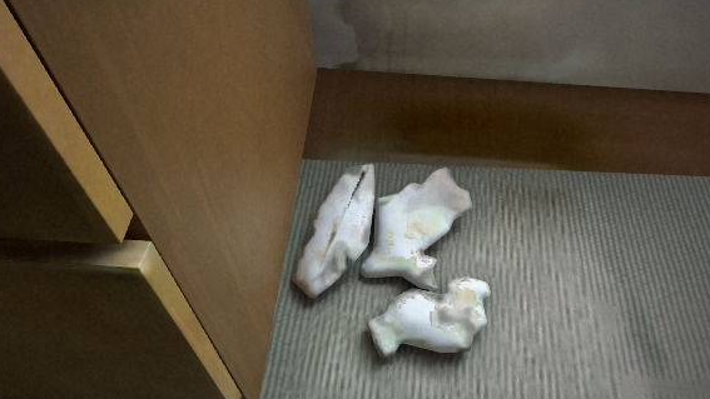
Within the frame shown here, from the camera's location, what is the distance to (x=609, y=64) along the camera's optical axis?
2.380 ft

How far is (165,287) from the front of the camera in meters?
0.284

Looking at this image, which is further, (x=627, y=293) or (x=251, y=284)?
(x=627, y=293)

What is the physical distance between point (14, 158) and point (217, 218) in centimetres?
17.2

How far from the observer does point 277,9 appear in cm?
52.3

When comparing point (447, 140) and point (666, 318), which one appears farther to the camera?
point (447, 140)

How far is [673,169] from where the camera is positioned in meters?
0.660

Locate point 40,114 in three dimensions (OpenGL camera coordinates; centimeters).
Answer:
(-10.4, 2.8, -18.6)

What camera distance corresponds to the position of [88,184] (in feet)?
0.705

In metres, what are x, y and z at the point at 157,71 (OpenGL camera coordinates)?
(-0.097, 0.062, -0.274)

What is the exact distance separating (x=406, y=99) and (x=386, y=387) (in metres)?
0.392

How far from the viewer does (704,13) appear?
655mm

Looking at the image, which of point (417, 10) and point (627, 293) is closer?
point (627, 293)

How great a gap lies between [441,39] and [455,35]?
1.8 centimetres

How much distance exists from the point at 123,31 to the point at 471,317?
1.233 ft

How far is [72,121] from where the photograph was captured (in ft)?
0.668

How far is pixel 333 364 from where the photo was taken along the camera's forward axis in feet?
1.673
